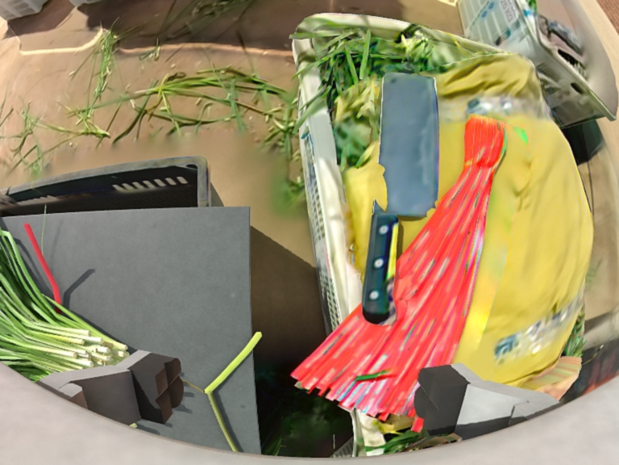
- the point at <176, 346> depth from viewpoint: 290 mm
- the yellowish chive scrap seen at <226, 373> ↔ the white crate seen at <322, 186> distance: 239 mm
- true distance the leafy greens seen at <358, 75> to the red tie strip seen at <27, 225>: 438 mm
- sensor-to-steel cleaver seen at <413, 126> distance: 283 mm
